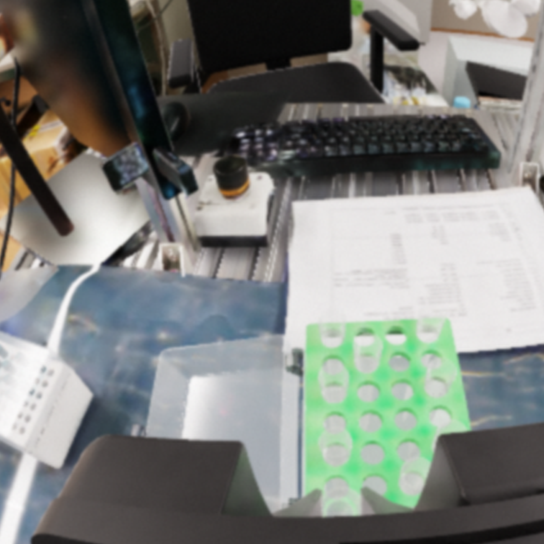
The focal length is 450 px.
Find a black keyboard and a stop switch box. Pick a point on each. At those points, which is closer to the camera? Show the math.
Black keyboard: pixel (341, 146), depth ≈ 55.0 cm
Stop switch box: pixel (233, 192), depth ≈ 44.6 cm
Comparison: 44.6 < 55.0
Closer: stop switch box
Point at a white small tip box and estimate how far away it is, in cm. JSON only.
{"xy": [18, 402], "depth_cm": 28.1}
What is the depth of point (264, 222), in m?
0.46
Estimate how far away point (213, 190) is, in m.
0.47
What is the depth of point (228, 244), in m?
0.48
